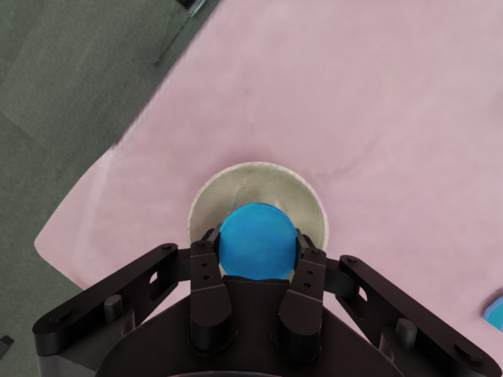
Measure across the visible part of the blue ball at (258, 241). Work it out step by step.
Actual span: about 5.2 cm
Opposite edges: (220, 239), (295, 243)
Span in pixels = sqrt((295 - 220)^2 + (243 - 239)^2) = 75 px
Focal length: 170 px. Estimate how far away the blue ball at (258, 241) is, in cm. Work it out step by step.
Depth = focal length * actual span / span in pixels = 170 * 5.2 / 75 = 11.8 cm
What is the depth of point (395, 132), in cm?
17.7
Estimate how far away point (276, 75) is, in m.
0.174
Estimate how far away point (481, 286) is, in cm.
19.9
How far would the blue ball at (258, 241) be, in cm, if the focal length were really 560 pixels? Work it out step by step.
Depth = focal length * actual span / span in pixels = 560 * 5.2 / 75 = 38.8 cm
